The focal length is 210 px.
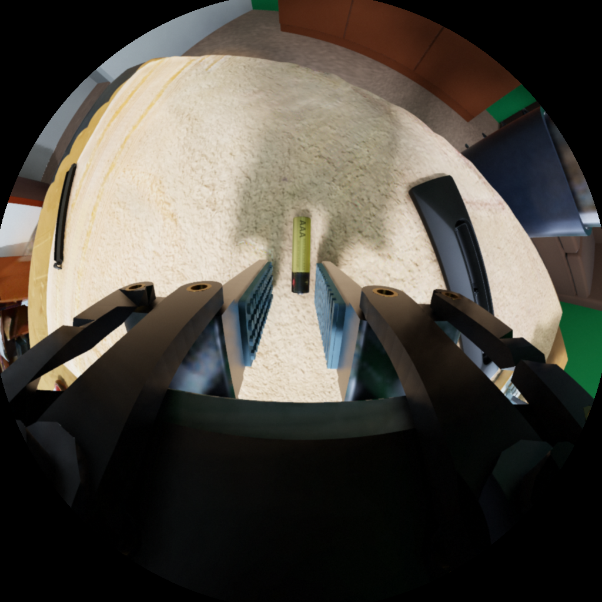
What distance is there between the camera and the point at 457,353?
0.022 metres

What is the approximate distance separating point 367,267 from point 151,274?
14.5 cm

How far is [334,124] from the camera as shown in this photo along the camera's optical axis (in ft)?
0.360

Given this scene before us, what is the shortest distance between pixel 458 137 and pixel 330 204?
60.09 inches

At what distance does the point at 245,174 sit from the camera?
115 mm

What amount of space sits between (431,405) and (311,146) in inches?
5.77

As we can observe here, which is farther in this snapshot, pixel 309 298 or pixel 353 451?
pixel 309 298

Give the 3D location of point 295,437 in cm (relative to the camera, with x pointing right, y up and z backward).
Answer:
(-0.1, -1.4, -1.8)

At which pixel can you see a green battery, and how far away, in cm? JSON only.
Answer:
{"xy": [304, 221], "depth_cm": 11.0}

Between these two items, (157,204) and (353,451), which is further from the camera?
(157,204)

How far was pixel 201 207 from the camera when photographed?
117 mm

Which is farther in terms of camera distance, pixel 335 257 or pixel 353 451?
pixel 335 257

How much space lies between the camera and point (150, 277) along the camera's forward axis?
0.123 meters

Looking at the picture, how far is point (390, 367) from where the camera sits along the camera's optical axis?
4.6 cm

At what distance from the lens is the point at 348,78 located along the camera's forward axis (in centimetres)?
73.1

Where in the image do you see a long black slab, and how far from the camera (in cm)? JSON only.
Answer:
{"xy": [462, 277], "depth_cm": 11.3}

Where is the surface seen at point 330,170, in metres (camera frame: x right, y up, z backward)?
(0.018, 0.082, -0.116)

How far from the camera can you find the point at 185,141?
0.355 feet

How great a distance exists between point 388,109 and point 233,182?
13.2 cm
